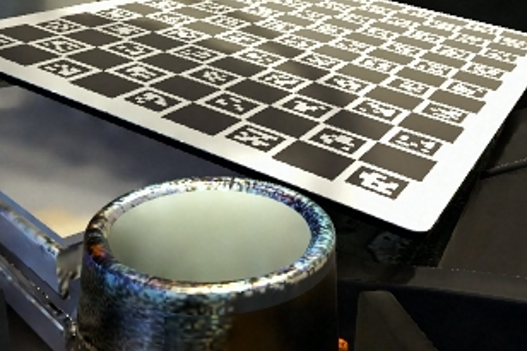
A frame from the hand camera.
- the spot at (x=438, y=309) lateral displacement from the fingertips: 67mm right.
- the spot at (x=351, y=0) fingertip range: 322mm.
- axial distance tip to the spot at (x=438, y=309): 11mm.
- offset from gripper axis to the spot at (x=166, y=137): 5mm left, then 34mm up.
- gripper-frame vertical shift to the spot at (x=438, y=309): 6mm down.
- fingertip plane to the spot at (x=166, y=137): 49mm.
